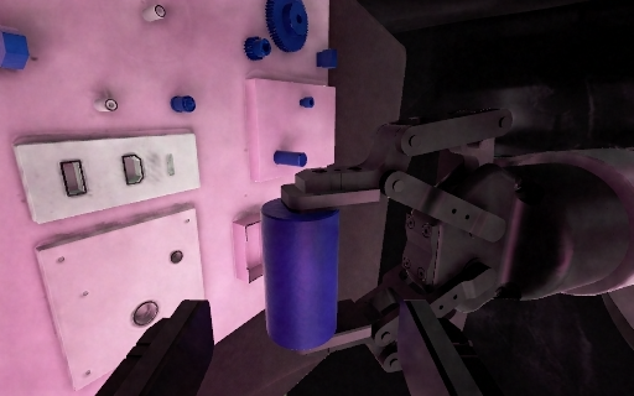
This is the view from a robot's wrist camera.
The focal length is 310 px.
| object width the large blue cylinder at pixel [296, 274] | 3.0 centimeters |
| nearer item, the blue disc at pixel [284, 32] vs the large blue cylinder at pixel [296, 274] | The large blue cylinder |
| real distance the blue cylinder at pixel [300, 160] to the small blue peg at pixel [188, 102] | 11.9 centimeters |
